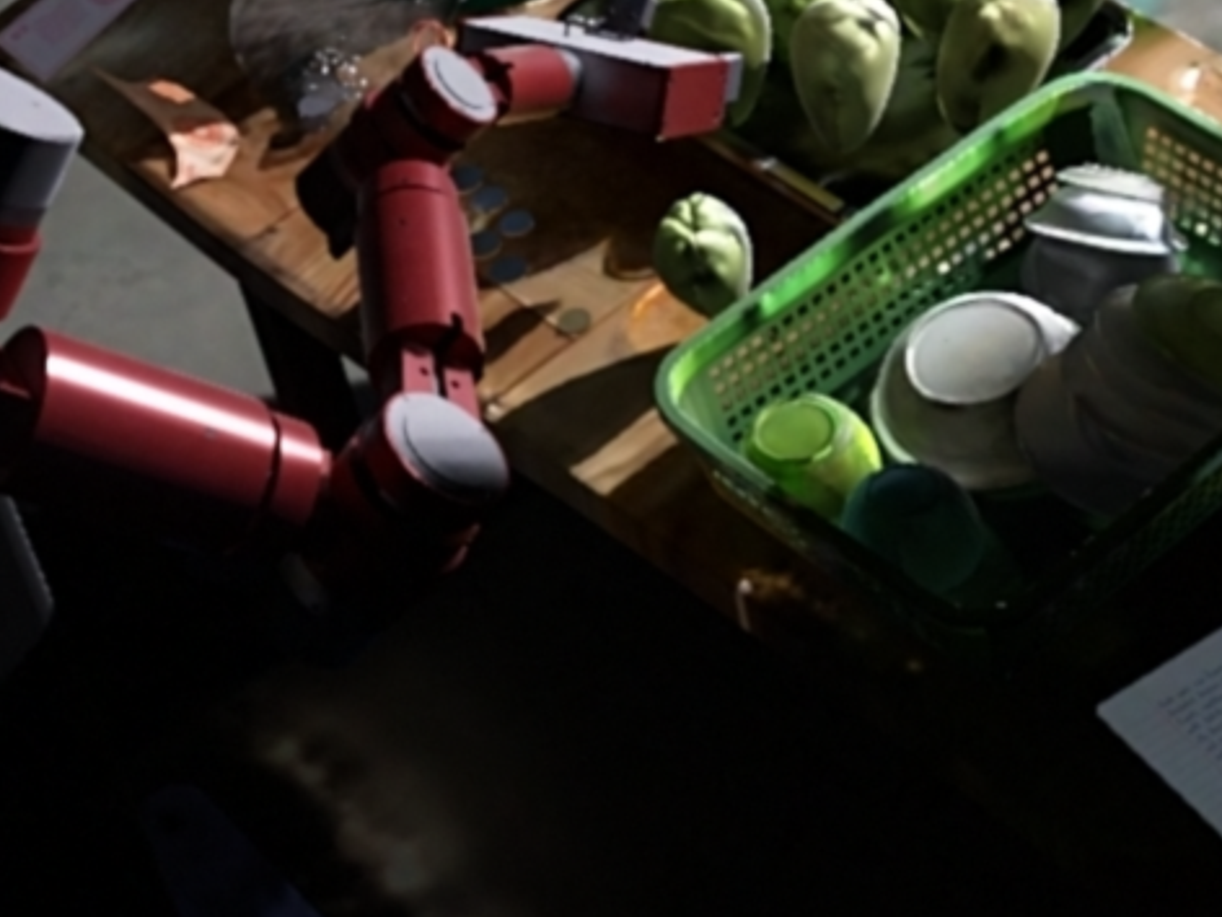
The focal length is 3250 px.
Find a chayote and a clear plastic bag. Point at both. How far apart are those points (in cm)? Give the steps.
Chayote: at (1005, 50), depth ≈ 207.2 cm
Clear plastic bag: at (358, 37), depth ≈ 228.6 cm
Difference in the image plane ≈ 43.1 cm
Depth difference = 228.6 - 207.2 = 21.4 cm
Distance = √(difference in the image plane² + depth difference²) = √(43.1² + 21.4²) = 48.1 cm
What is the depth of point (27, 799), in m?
2.281
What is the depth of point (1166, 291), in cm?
195.3
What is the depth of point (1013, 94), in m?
2.102
